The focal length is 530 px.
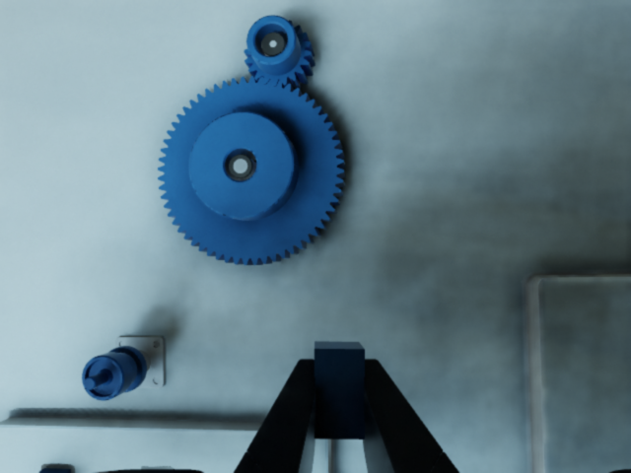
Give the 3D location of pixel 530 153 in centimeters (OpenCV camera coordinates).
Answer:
(7.0, -2.7, 17.3)

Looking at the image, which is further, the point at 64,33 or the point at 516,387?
the point at 64,33

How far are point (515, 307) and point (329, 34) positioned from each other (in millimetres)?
111

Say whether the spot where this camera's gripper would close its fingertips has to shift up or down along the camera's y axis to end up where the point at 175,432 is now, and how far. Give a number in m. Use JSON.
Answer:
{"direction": "down", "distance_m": 0.029}

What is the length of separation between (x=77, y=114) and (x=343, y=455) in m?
0.152

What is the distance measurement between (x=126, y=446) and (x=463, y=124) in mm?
155

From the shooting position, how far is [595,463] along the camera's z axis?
154 mm

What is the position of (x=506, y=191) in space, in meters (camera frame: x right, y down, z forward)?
(0.062, -0.015, 0.173)

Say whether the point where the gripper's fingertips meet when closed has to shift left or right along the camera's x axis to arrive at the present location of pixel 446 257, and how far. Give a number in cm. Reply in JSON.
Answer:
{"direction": "right", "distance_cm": 3.8}

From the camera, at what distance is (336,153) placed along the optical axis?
0.560 feet

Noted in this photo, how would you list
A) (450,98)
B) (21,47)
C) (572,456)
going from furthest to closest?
(21,47) → (450,98) → (572,456)

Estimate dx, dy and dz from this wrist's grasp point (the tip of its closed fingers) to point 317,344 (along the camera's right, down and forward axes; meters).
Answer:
(-0.004, -0.008, -0.002)

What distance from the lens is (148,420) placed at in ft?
0.604

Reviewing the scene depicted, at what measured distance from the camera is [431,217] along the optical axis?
0.176 metres

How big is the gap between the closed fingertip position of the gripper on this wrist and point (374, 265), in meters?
0.051

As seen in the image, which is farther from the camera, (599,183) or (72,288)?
(72,288)

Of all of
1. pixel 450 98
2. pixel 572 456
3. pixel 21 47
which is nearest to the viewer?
pixel 572 456

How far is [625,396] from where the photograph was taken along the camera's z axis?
154mm

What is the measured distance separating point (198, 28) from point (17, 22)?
7.0 cm

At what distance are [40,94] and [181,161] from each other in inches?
2.57

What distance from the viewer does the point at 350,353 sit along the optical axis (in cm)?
12.6

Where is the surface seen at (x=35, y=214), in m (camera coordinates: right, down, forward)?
(-0.102, -0.008, 0.193)

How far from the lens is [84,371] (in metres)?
0.161

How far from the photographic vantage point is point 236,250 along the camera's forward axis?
0.569 feet

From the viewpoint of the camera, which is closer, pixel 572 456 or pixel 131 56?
pixel 572 456

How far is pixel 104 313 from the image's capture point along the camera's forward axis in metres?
0.189

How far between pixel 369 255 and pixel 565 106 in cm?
8.0
